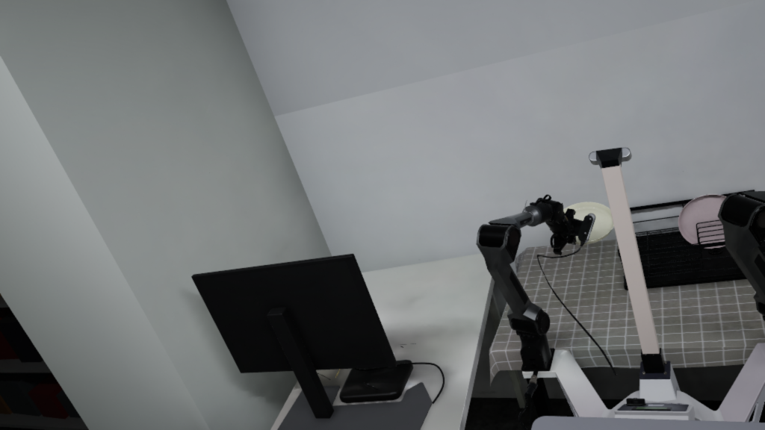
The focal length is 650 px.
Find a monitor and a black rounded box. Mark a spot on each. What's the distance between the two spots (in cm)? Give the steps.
Monitor: pixel (277, 302), depth ≈ 179.9 cm
Black rounded box: pixel (355, 389), depth ≈ 195.2 cm
Difference in the image plane ≈ 34.8 cm
Depth difference = 195.2 − 179.9 = 15.3 cm
Total distance = √(difference in the image plane² + depth difference²) = √(34.8² + 15.3²) = 38.0 cm
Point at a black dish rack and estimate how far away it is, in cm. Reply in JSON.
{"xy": [693, 246], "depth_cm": 186.2}
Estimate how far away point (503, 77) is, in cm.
214.8
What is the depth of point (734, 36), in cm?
184.3
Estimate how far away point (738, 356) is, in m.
1.643
